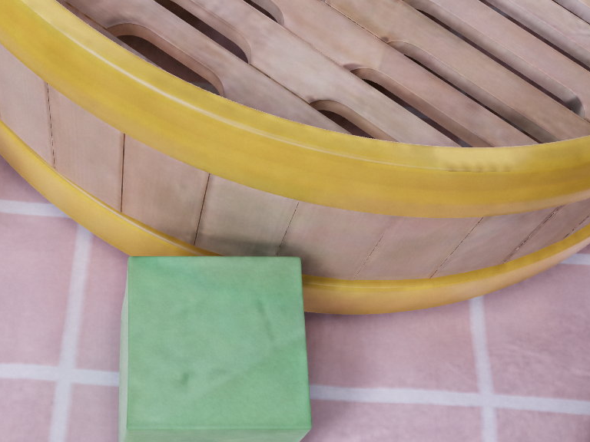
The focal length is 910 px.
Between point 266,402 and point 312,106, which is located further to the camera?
point 312,106

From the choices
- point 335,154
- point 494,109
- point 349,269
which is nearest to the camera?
point 335,154

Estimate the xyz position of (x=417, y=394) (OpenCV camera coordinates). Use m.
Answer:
(0.028, 0.040, 0.207)

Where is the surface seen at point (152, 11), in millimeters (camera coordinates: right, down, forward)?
(-33, -49, 211)

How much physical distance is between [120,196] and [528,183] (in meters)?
0.084

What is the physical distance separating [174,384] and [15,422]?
4.5 centimetres

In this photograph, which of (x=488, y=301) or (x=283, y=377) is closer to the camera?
(x=283, y=377)

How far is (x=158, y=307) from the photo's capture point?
17.2 cm

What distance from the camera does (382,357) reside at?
0.692 feet

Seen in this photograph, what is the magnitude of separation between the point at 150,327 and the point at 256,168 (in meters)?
0.037

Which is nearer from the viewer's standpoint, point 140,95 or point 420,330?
point 140,95

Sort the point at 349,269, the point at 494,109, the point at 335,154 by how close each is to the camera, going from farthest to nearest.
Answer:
the point at 494,109, the point at 349,269, the point at 335,154

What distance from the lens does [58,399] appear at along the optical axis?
19.3 centimetres

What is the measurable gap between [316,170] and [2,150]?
90 millimetres

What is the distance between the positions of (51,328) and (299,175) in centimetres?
7.4

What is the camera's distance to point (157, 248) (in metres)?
0.201

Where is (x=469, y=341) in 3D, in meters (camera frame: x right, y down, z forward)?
(0.042, 0.029, 0.218)

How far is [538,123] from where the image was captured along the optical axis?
0.217 metres

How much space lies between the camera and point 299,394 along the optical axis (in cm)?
17.0

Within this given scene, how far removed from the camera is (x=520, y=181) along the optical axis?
0.540 ft

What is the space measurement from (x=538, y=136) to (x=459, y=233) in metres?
0.050

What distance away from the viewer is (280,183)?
16.2 cm

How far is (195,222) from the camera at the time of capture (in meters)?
0.189
